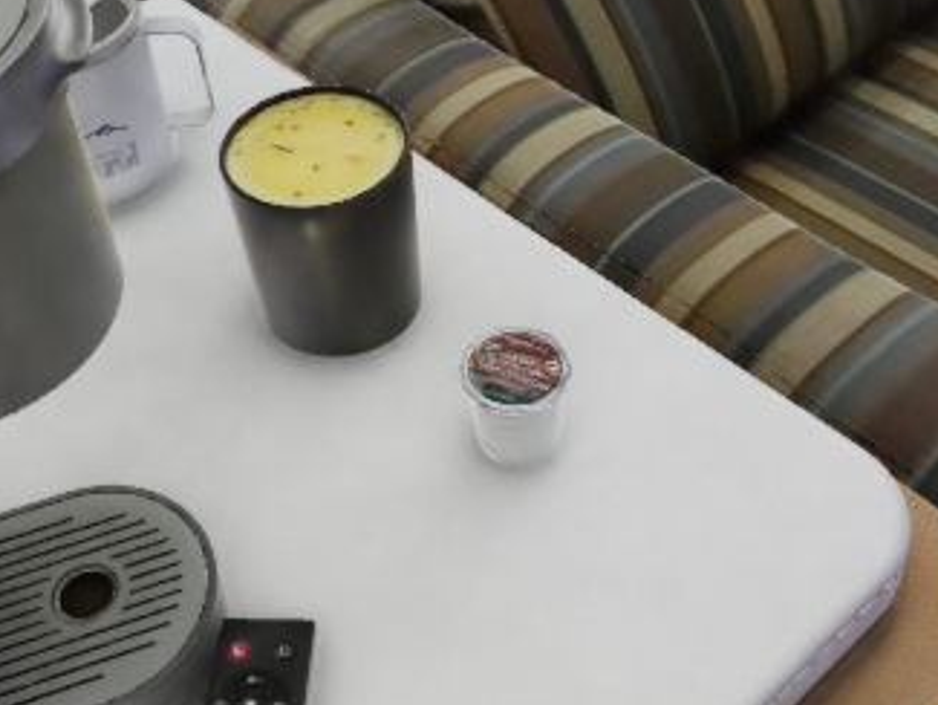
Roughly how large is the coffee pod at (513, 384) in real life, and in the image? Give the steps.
Real span ≈ 6.2 cm
Endpoints: (513, 323), (513, 465)
Span in pixels = 465 − 323 = 142 px
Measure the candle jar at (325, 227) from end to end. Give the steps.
Real span ≈ 13.0 cm
Endpoints: (305, 87), (344, 355)
Span in pixels = √((344 − 305)² + (355 − 87)²) = 271 px
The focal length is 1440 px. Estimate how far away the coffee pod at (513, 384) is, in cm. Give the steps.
Depth = focal length × real span / span in pixels = 1440 × 6.2 / 142 = 62.9 cm
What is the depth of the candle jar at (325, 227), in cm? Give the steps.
Depth = focal length × real span / span in pixels = 1440 × 13.0 / 271 = 69.1 cm
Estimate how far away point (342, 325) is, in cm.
67.8
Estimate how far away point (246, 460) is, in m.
0.655
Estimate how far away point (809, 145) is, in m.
1.137
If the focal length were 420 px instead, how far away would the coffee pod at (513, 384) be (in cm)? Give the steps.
Depth = focal length × real span / span in pixels = 420 × 6.2 / 142 = 18.3 cm
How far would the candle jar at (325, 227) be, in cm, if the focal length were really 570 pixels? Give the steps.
Depth = focal length × real span / span in pixels = 570 × 13.0 / 271 = 27.3 cm
